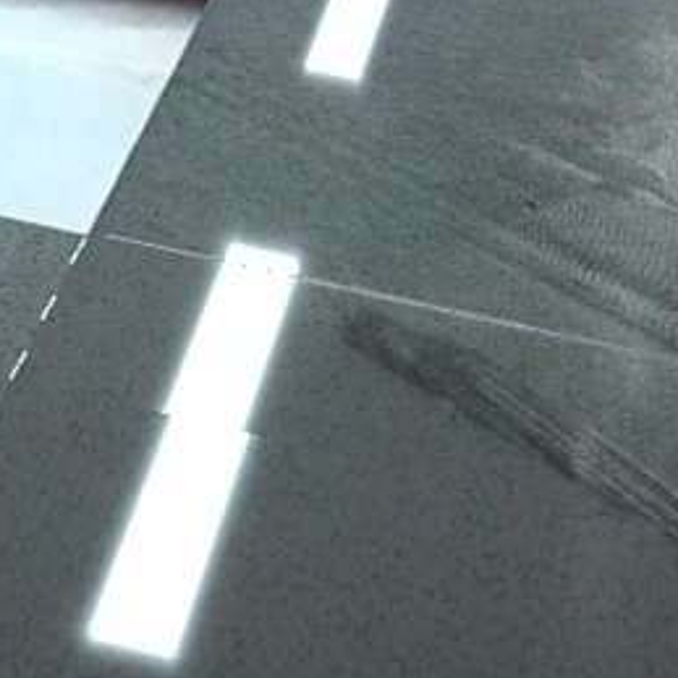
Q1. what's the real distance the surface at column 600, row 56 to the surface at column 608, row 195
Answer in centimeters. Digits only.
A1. 19

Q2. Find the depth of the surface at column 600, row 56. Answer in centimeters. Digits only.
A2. 117

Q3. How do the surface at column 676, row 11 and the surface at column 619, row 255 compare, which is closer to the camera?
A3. surface at column 619, row 255

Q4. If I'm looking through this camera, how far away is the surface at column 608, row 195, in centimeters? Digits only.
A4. 105

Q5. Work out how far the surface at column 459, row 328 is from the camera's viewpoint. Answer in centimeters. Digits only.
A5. 95

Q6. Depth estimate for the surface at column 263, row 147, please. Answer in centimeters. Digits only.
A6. 105

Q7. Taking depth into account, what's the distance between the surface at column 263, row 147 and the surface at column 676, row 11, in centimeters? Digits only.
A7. 46

